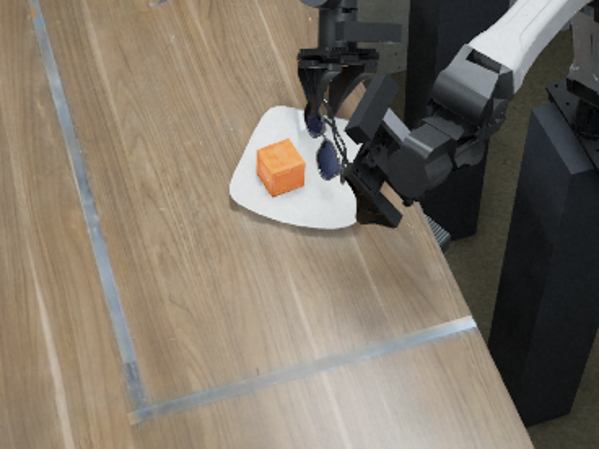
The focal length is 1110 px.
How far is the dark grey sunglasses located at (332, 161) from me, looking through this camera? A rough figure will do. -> Roughly 1.6 metres
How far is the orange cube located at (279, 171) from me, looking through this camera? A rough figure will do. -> Roughly 1.6 metres
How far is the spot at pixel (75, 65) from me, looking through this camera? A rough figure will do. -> Roughly 1.8 metres
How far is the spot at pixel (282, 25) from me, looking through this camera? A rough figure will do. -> Roughly 1.9 metres
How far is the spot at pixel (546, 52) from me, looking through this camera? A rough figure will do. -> Roughly 3.0 metres
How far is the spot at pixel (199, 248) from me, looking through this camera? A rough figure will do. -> Roughly 1.6 metres
